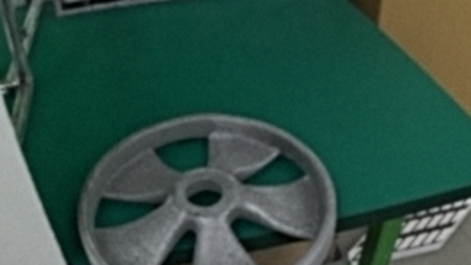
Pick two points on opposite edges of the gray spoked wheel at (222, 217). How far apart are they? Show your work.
Actual size ≈ 27.8 cm
Edge pixels: (78, 217), (335, 217)
Apparent size = 335 - 78 = 257 px
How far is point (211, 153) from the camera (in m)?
0.622
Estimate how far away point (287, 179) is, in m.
0.596
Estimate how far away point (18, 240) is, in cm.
44.2
